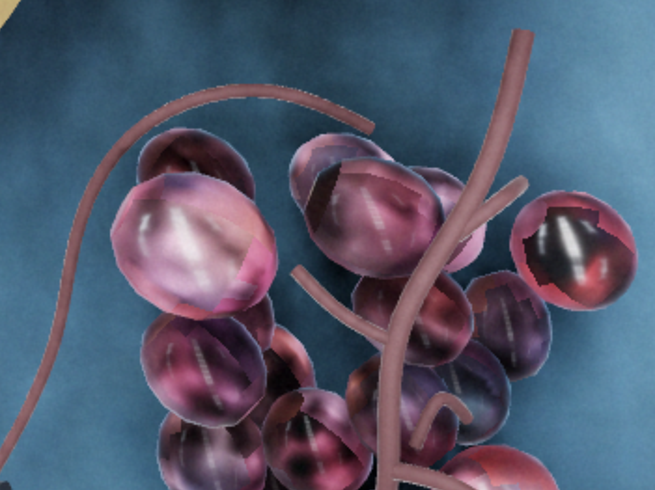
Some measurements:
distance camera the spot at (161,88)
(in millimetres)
201 mm.
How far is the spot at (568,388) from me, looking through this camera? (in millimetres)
205 mm.
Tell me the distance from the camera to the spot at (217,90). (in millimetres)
166 mm.
